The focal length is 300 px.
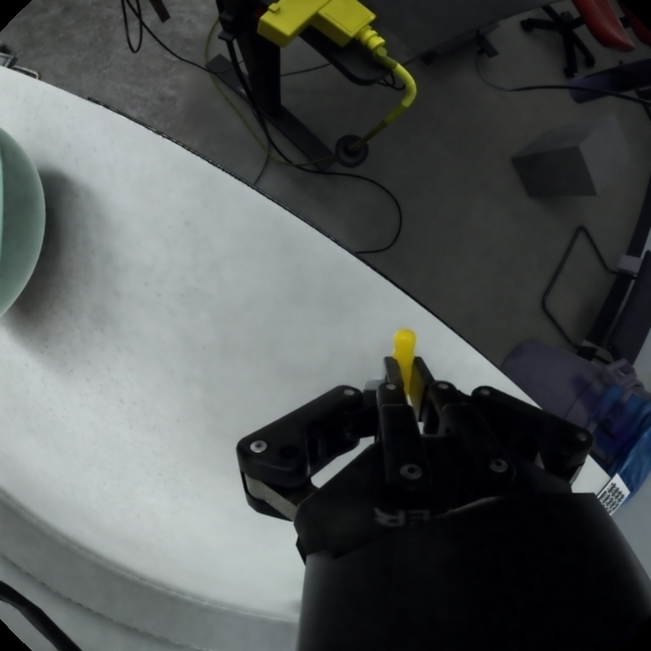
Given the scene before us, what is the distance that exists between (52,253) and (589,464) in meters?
0.81

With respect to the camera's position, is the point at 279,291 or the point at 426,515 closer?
the point at 426,515

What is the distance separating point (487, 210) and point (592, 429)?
3.087 feet

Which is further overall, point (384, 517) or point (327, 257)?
point (327, 257)

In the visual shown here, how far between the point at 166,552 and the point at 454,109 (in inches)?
60.46

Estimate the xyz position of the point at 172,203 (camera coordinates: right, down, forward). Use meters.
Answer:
(-0.107, -0.085, 0.180)

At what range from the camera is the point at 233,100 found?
0.84m

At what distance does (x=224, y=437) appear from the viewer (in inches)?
9.50

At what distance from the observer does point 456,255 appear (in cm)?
111.6

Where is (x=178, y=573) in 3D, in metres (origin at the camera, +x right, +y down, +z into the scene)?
(-0.228, 0.384, 0.315)

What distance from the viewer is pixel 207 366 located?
0.22 meters

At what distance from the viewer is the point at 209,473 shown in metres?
0.25

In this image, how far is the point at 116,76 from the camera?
27.82 inches

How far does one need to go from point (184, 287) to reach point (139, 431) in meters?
0.15

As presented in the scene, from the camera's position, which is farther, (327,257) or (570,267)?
(570,267)

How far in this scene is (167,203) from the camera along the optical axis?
0.589 feet

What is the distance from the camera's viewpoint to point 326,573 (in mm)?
42

